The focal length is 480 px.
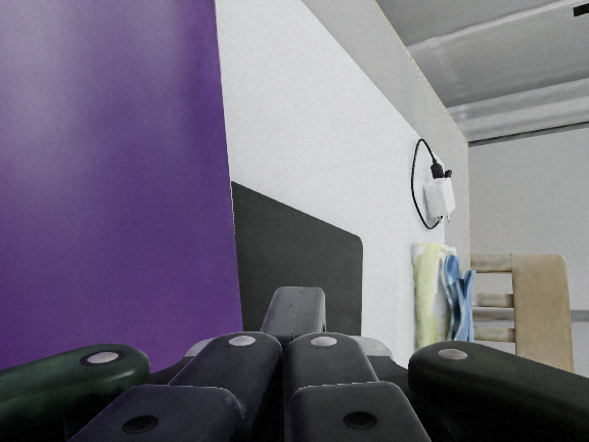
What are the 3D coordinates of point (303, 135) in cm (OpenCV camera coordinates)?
(0.8, -7.1, 39.9)

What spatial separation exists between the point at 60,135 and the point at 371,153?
0.36 m

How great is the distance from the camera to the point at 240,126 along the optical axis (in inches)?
13.15

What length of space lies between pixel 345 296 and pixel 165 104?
0.743ft

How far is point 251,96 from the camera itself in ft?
1.14

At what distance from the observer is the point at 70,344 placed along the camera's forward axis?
182mm

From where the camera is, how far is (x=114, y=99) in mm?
214

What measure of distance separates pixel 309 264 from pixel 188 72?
166mm

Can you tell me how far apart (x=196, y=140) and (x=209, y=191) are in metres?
0.03

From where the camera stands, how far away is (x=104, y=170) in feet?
0.67

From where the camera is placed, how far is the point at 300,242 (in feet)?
1.15

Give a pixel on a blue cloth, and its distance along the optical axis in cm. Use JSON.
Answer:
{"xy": [453, 282], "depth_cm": 58.3}

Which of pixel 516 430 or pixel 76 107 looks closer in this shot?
pixel 516 430

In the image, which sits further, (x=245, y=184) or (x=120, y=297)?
(x=245, y=184)

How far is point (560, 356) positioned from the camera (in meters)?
0.83

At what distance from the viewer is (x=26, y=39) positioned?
184 mm

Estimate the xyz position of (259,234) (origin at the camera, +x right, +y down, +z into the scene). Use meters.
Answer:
(-0.023, 0.009, 0.314)

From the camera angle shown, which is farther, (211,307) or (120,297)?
(211,307)
